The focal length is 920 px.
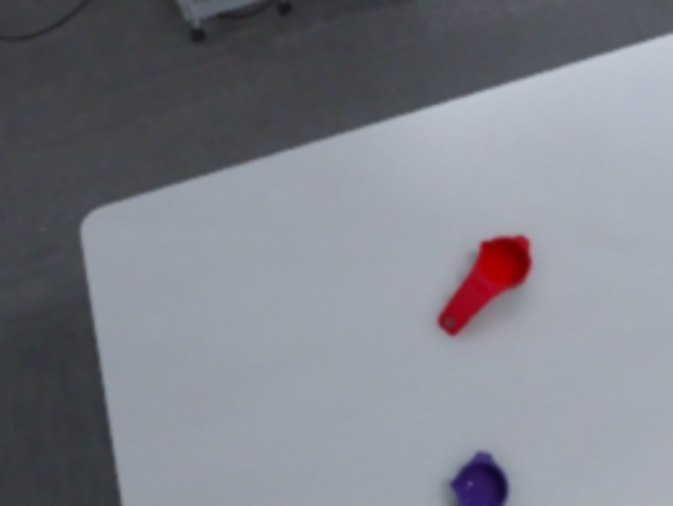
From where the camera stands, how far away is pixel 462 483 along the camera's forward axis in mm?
965

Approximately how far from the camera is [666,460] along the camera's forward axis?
3.129ft

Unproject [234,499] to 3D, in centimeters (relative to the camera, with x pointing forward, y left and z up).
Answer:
(99.9, 10.6, -25.5)

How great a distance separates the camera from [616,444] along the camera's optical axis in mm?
967

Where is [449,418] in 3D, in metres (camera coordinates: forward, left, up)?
(1.003, -0.121, -0.175)

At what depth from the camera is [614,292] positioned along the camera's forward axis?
1037mm

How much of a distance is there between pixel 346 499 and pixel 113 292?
1.228 ft

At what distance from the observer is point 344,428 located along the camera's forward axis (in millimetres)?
1015

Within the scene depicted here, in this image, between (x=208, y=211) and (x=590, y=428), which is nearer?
(x=590, y=428)

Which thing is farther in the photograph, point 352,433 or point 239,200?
point 239,200

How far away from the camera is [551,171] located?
1113 mm

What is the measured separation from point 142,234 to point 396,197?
318 millimetres

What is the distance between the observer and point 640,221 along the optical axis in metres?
1.069

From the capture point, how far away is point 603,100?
1.147 m

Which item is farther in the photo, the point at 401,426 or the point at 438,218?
the point at 438,218

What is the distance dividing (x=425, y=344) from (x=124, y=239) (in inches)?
15.64

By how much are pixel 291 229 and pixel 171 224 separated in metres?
0.153
